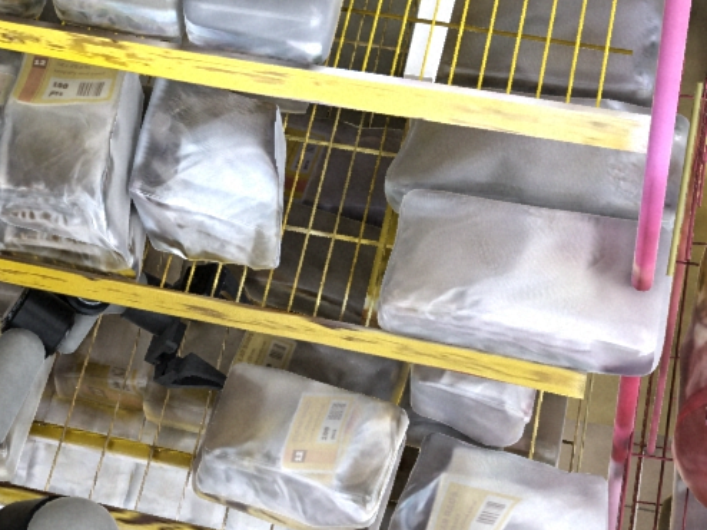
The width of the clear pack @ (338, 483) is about 0.2 m.
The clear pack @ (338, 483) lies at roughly 1.9 m from the camera.
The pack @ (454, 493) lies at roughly 1.9 m from the camera.
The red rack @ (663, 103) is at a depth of 1.5 m.
